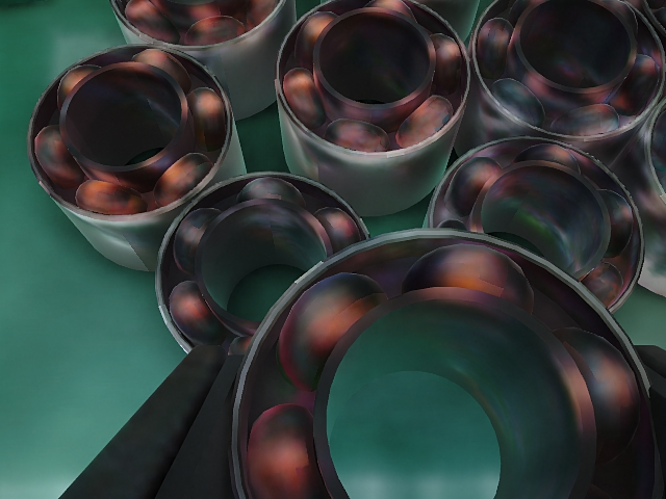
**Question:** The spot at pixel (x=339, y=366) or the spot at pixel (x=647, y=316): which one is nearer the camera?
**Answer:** The spot at pixel (x=339, y=366).

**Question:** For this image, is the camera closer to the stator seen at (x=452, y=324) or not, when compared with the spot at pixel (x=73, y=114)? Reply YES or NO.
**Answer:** YES.

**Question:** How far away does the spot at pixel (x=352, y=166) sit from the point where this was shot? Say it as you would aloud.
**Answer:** One hundred fifty-seven millimetres.

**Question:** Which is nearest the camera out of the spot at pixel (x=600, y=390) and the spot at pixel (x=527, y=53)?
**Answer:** The spot at pixel (x=600, y=390).

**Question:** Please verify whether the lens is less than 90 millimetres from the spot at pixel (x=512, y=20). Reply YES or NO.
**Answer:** NO.

